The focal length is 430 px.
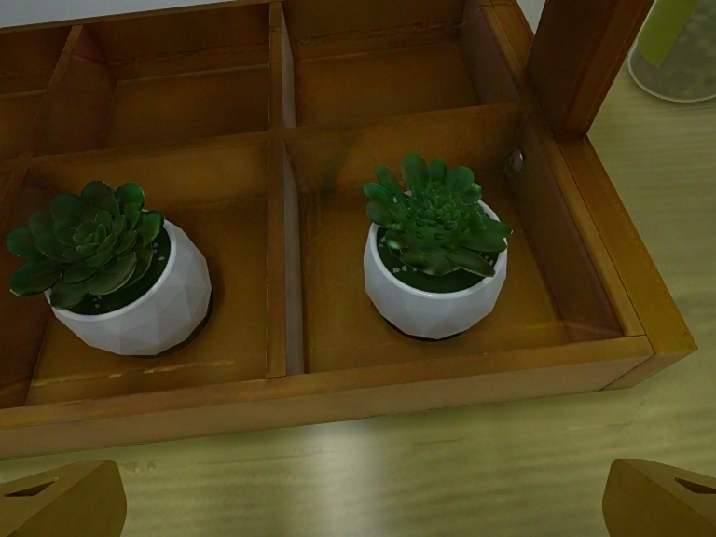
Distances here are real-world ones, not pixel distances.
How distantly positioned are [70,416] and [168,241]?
72 mm

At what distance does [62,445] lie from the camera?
17.5 centimetres

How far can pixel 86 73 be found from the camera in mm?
269

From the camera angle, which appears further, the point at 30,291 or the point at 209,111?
the point at 209,111

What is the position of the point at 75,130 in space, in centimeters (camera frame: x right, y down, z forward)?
(-16.5, -8.1, 25.2)

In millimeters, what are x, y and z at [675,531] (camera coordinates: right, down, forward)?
(46, 38, 63)

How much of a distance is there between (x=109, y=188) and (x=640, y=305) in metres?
0.208

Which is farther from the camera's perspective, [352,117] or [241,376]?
[352,117]

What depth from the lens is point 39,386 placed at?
0.646ft

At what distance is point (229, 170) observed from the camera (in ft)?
0.738

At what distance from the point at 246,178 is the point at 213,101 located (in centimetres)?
9.5

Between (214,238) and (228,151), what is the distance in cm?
4.8

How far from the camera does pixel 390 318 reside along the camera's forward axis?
17.9 cm

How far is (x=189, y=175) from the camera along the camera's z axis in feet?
0.740

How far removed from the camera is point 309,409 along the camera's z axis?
0.165 metres

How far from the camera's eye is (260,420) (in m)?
0.173

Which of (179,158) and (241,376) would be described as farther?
(179,158)
